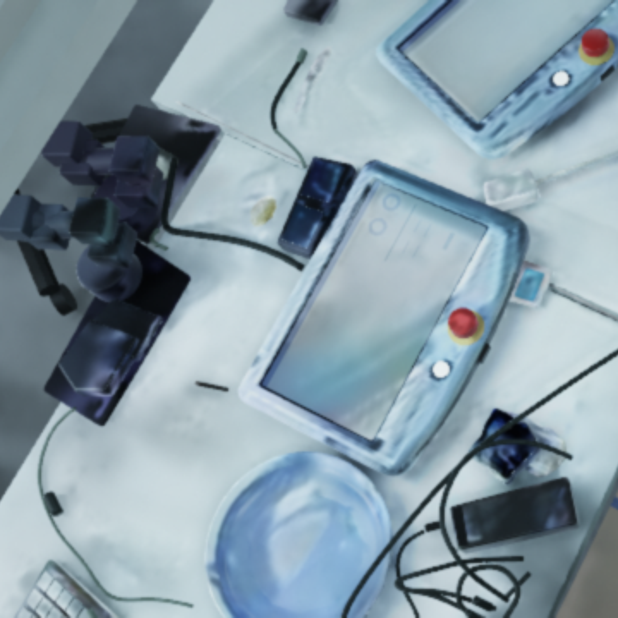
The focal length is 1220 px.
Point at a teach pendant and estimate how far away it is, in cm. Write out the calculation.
Location: (363, 332)
Opposite edges: (322, 442), (462, 194)
Apparent span = √((462 − 322)² + (442 − 194)²) = 285 px
Physical span ≈ 30.2 cm
Distance = focal length × physical span ÷ apparent span = 1220 × 30.2 ÷ 285 = 129.3 cm
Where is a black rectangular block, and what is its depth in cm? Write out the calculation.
Location: (512, 512)
Opposite edges: (453, 529), (574, 502)
Apparent span = √((574 − 453)² + (529 − 502)²) = 124 px
Physical span ≈ 12.2 cm
Distance = focal length × physical span ÷ apparent span = 1220 × 12.2 ÷ 124 = 120.0 cm
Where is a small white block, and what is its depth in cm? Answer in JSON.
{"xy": [505, 193], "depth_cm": 130.7}
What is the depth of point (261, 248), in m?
1.346
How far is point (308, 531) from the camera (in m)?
1.243
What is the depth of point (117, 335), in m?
1.342
